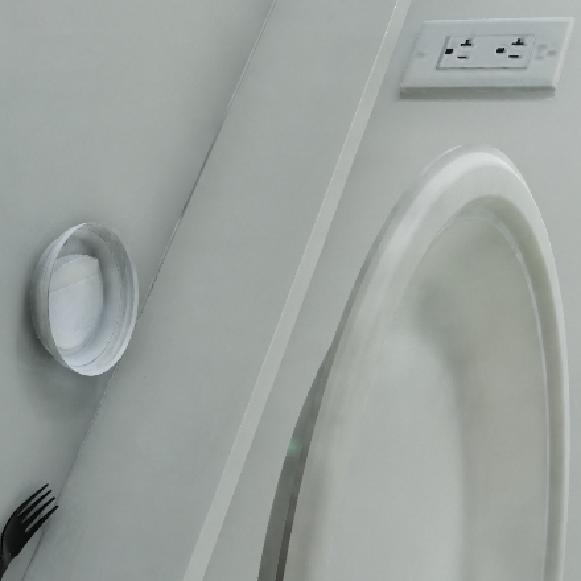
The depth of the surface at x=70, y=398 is 31.3 inches.
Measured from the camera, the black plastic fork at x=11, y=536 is 29.3 inches away.
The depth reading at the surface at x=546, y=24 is 36.1 inches.
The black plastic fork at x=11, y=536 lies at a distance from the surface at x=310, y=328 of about 9.0 inches.
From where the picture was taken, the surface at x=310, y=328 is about 32.7 inches away.
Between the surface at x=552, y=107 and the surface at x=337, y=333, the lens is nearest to the surface at x=337, y=333.
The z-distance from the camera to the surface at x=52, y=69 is 30.0 inches.
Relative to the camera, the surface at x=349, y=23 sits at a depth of 38.0 inches.
